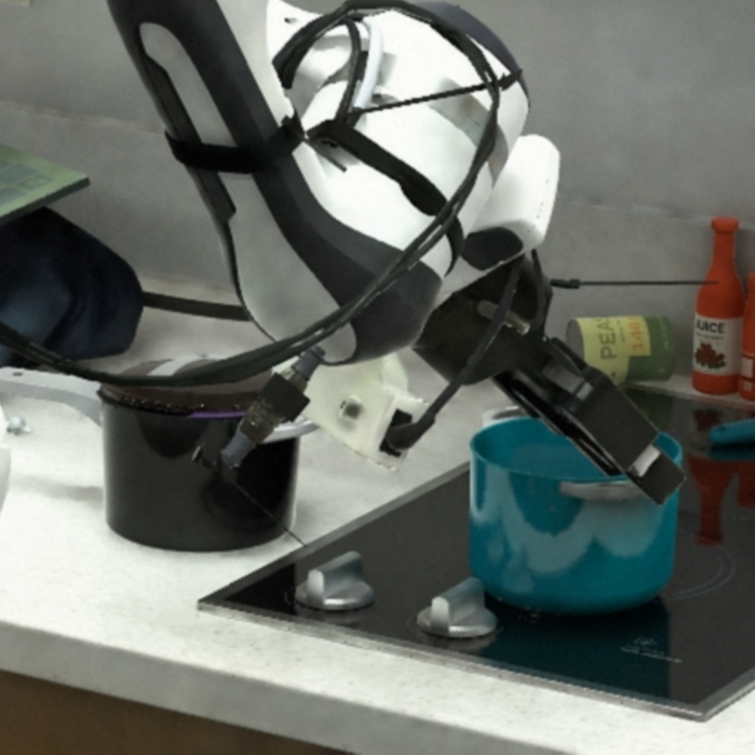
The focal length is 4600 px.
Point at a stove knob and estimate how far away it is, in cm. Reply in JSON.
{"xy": [463, 614], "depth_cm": 240.8}
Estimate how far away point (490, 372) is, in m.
2.310
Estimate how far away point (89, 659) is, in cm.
240.3
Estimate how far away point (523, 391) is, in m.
2.334
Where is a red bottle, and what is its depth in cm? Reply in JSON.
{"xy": [714, 351], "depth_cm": 283.5}
